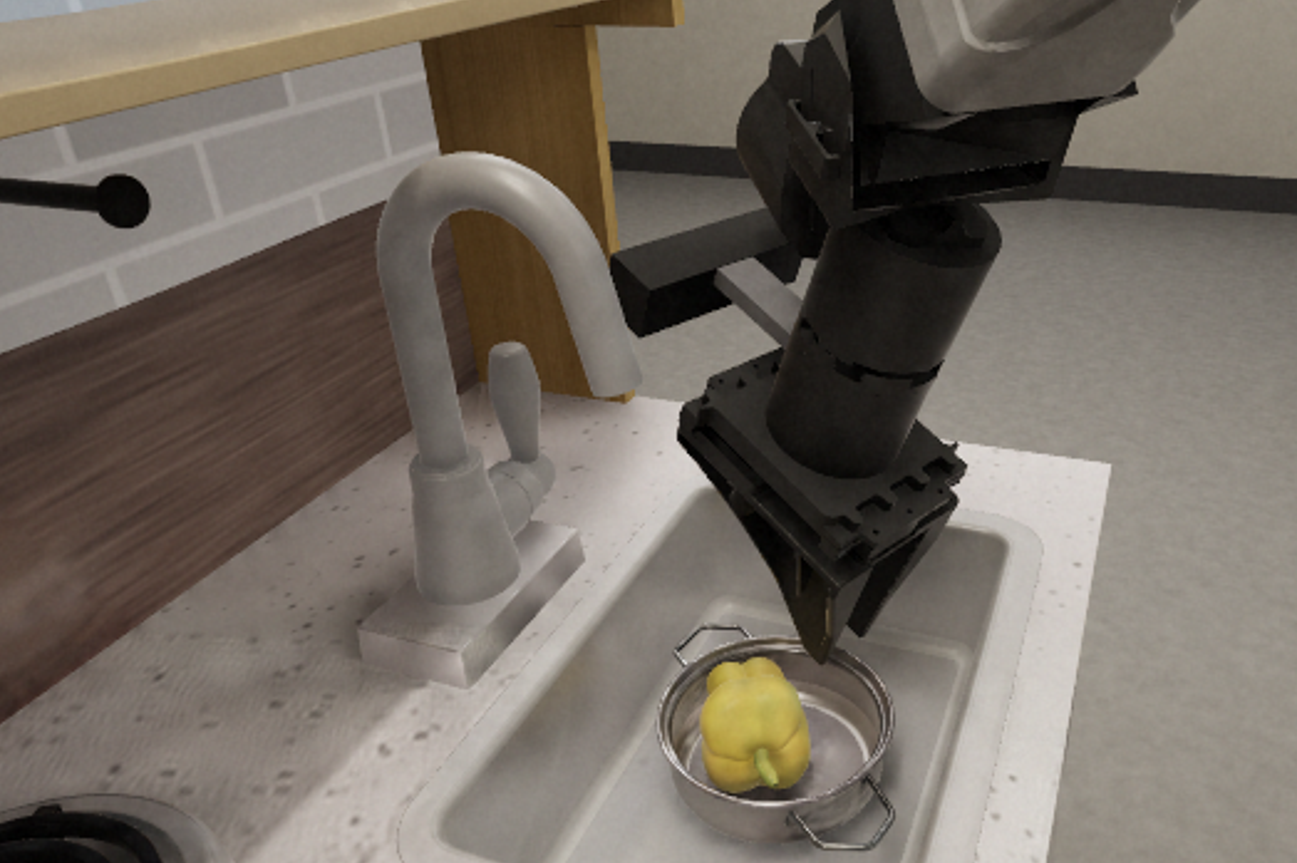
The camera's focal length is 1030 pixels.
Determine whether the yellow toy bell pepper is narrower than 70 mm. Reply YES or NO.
YES
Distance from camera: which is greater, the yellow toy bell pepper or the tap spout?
the yellow toy bell pepper
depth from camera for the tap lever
~444 mm
